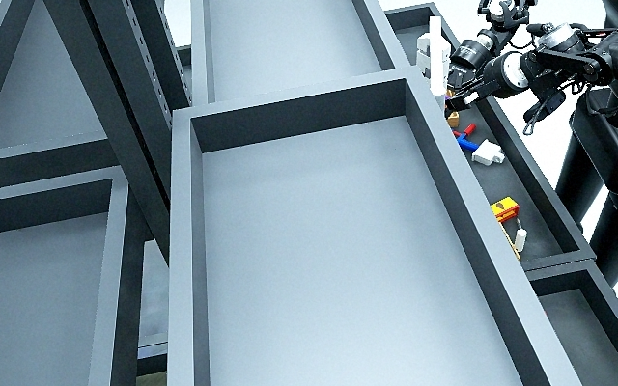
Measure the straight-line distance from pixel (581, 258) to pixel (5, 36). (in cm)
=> 129.2
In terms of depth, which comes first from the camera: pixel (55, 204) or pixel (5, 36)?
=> pixel (55, 204)
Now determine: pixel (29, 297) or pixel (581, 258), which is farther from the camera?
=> pixel (581, 258)
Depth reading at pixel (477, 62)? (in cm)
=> 122.8
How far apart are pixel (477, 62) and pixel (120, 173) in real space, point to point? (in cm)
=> 77.8
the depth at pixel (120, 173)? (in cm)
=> 82.9
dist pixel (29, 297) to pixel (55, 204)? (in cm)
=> 14.0
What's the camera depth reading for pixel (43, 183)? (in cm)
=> 83.2
